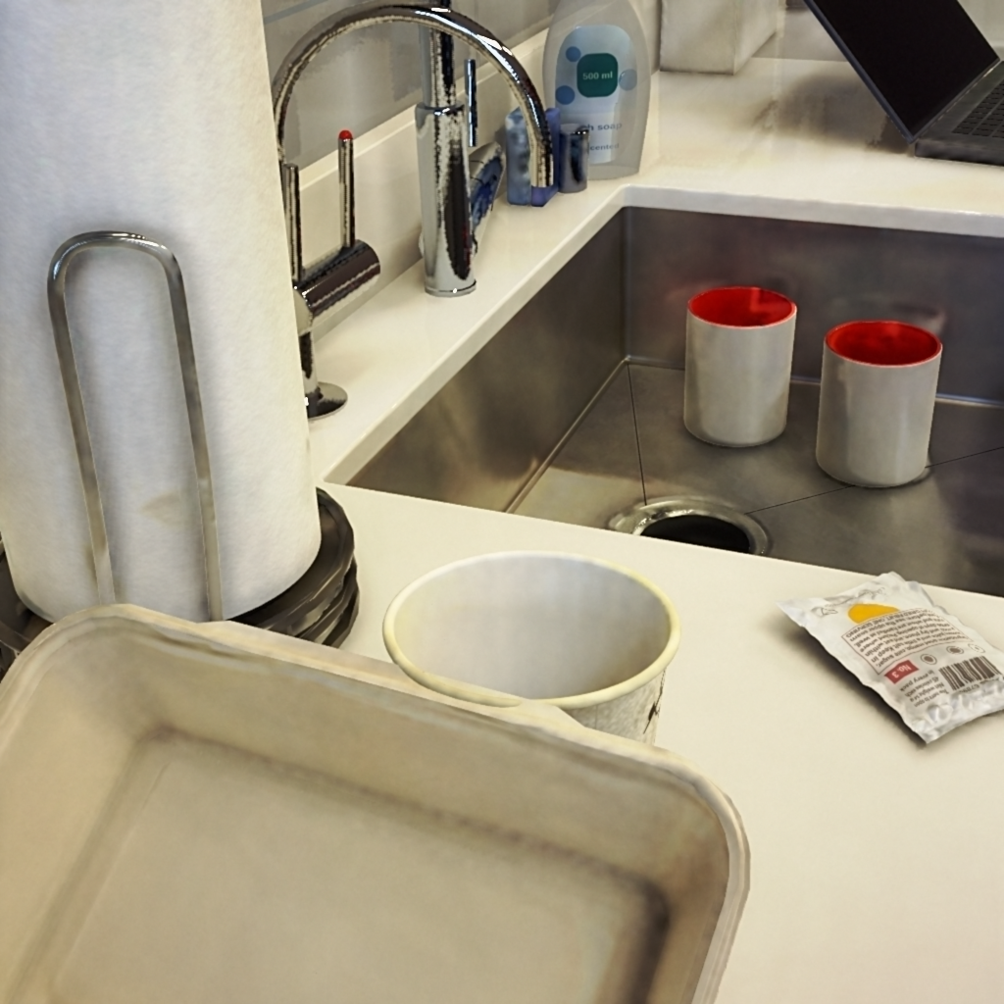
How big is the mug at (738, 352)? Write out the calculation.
True size ≈ 13.5 cm
Edge pixels: (733, 446), (743, 287)
Size in pixels = √((743 − 733)² + (446 − 287)²) = 159 px
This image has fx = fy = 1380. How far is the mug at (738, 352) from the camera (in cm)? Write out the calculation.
Depth = focal length × true size ÷ size in pixels = 1380 × 13.5 ÷ 159 = 117.2 cm
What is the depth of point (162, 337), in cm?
50.6
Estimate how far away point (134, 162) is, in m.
0.47
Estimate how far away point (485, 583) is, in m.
0.46
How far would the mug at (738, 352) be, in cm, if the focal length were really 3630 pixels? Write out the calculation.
Depth = focal length × true size ÷ size in pixels = 3630 × 13.5 ÷ 159 = 308.2 cm
